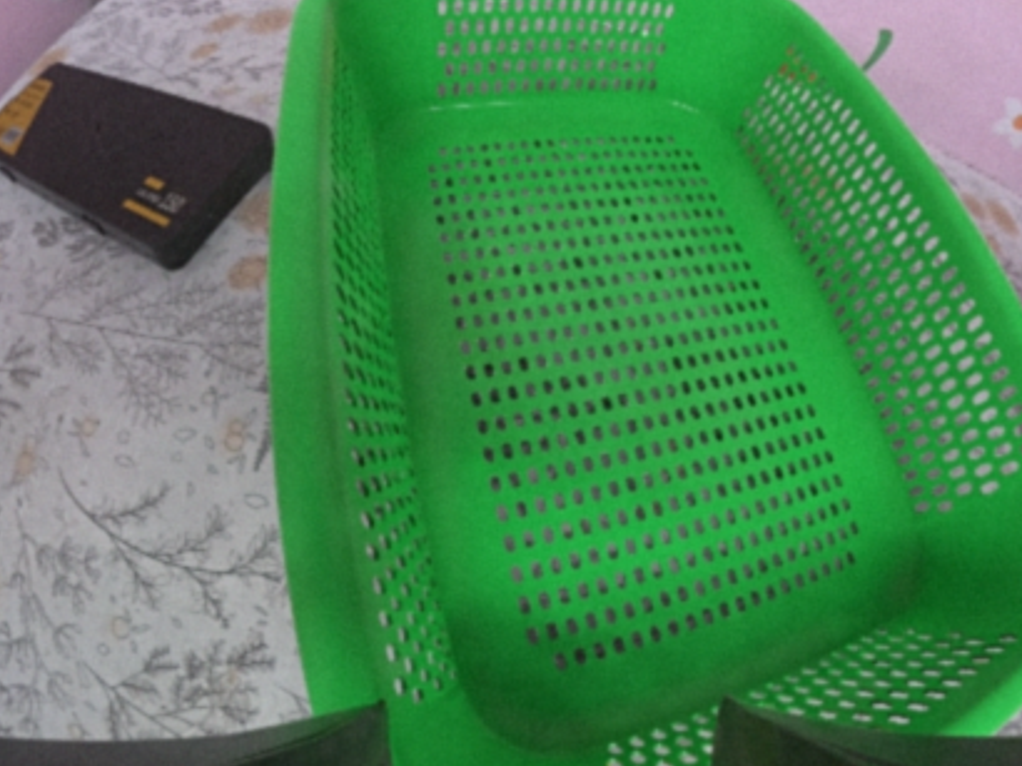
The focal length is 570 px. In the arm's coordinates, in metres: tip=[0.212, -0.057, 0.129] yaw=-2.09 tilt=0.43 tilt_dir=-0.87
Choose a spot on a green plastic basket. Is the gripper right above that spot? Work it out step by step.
Green plastic basket: pixel (980, 567)
Where the gripper would land: (496, 681)
Gap right in the image ≈ 0.191 m
Gap up in the image ≈ 0.024 m
Image right, in the arm's axes = (cos(yaw), sin(yaw)) = (cos(-2.09), sin(-2.09)) = (-0.496, -0.868)
Image up, in the arm's axes = (-sin(yaw), cos(yaw)) = (0.868, -0.496)
Move = gap right · image right + gap up · image up = 0.191 · (-0.496, -0.868) + 0.024 · (0.868, -0.496) = (-0.074, -0.178) m
Target = tip + move = (0.212, -0.057) + (-0.074, -0.178) = (0.138, -0.235) m
Distance to move = √((-0.074)² + (-0.178)²) = 0.193 m
Lined up (within 0.02 m)? 0.193 ≥ 0.02, so no
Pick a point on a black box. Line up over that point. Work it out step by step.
Black box: pixel (148, 138)
Where the gripper would land: (496, 681)
Gap right in the image ≈ -0.208 m
Gap up in the image ≈ 0.239 m
Image right, in the arm's axes = (cos(yaw), sin(yaw)) = (cos(-2.09), sin(-2.09)) = (-0.496, -0.868)
Image up, in the arm's axes = (-sin(yaw), cos(yaw)) = (0.868, -0.496)
Move = gap right · image right + gap up · image up = -0.208 · (-0.496, -0.868) + 0.239 · (0.868, -0.496) = (0.311, 0.062) m
Target = tip + move = (0.212, -0.057) + (0.311, 0.062) = (0.523, 0.005) m
Distance to move = √(0.311² + 0.062²) = 0.317 m
Lined up before the move (within 0.02 m)? 0.317 ≥ 0.02, so no
